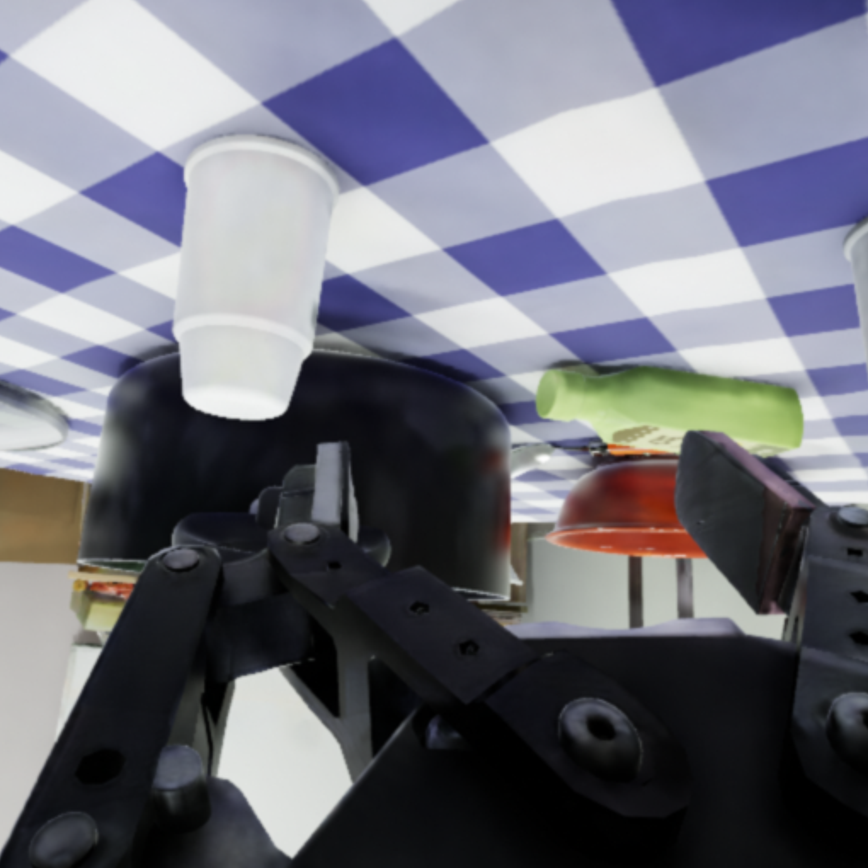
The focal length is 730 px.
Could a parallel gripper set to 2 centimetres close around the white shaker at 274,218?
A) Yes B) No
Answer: B) No
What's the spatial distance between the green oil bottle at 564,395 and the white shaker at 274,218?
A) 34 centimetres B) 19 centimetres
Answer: B) 19 centimetres
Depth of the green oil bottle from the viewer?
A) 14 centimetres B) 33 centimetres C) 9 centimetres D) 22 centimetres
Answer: B) 33 centimetres
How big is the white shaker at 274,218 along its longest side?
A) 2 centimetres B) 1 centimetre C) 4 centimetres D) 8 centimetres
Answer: D) 8 centimetres
